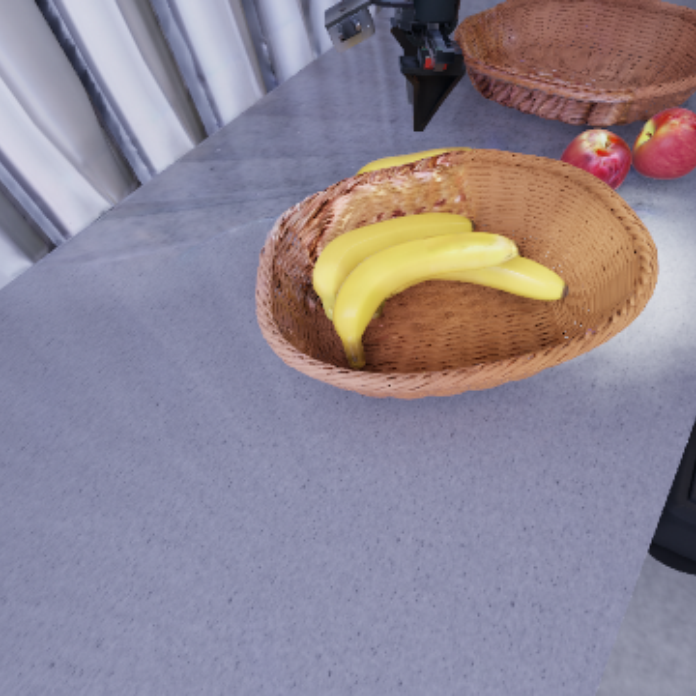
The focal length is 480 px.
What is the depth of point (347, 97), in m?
0.81
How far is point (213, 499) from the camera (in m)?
0.42
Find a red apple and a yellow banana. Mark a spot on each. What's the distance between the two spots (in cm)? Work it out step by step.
Red apple: pixel (664, 132), depth ~ 53.1 cm
Yellow banana: pixel (376, 269), depth ~ 45.5 cm
Difference across the image ~ 35.9 cm
Depth difference = 53.1 - 45.5 = 7.6 cm
Distance = sqrt(difference across the image**2 + depth difference**2) = sqrt(35.9**2 + 7.6**2) = 36.7 cm
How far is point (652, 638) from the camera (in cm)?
96.8
